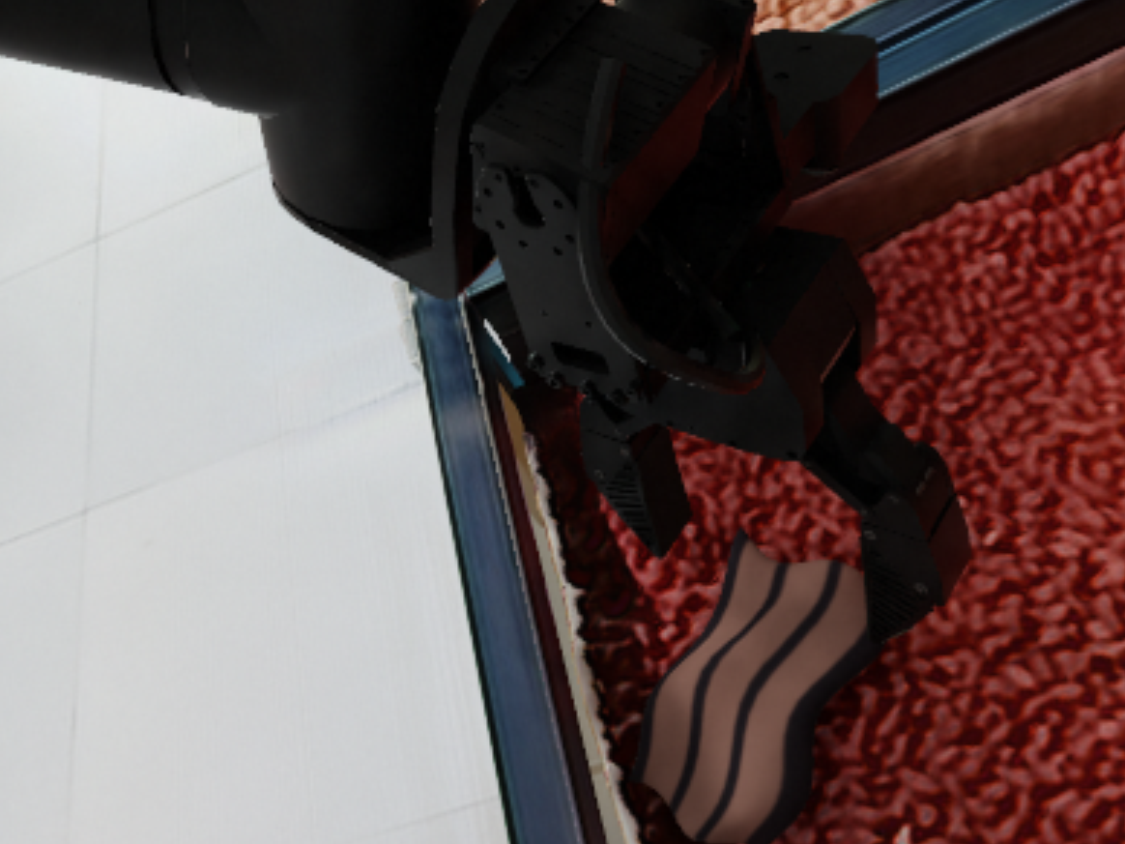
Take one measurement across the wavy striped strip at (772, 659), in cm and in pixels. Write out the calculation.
Physical size ≈ 12.9 cm
Opposite edges: (686, 834), (821, 560)
Apparent size = √((821 − 686)² + (834 − 560)²) = 305 px
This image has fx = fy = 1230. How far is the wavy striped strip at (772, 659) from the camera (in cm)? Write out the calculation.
Depth = focal length × physical size ÷ apparent size = 1230 × 12.9 ÷ 305 = 52.0 cm
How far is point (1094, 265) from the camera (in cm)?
58.9
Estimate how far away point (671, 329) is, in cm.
37.4
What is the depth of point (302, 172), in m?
0.400
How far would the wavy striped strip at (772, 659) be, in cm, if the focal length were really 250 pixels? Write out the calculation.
Depth = focal length × physical size ÷ apparent size = 250 × 12.9 ÷ 305 = 10.6 cm
